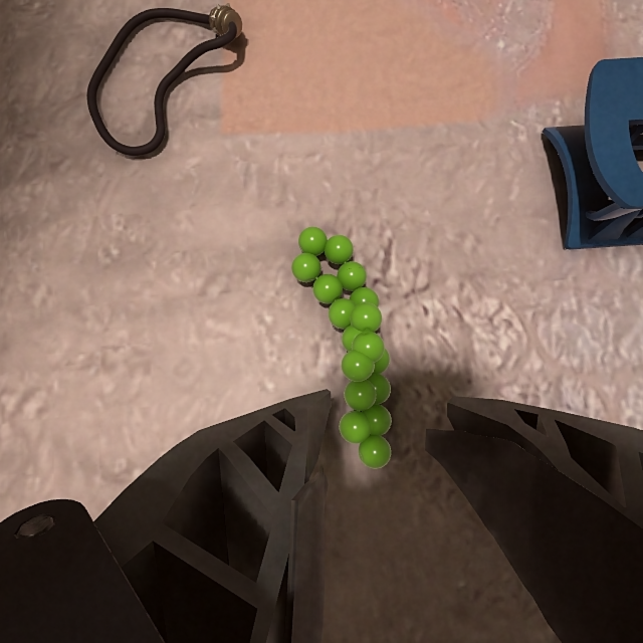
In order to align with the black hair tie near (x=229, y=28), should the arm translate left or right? left
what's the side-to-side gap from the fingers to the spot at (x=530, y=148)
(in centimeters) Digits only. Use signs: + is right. +6.4
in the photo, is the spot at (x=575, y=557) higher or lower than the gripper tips lower
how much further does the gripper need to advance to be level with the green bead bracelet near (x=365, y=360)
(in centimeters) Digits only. 2.5
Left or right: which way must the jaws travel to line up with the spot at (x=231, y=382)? left
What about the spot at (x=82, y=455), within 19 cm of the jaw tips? yes
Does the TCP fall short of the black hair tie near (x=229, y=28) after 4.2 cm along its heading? yes
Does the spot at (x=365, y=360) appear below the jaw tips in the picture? no
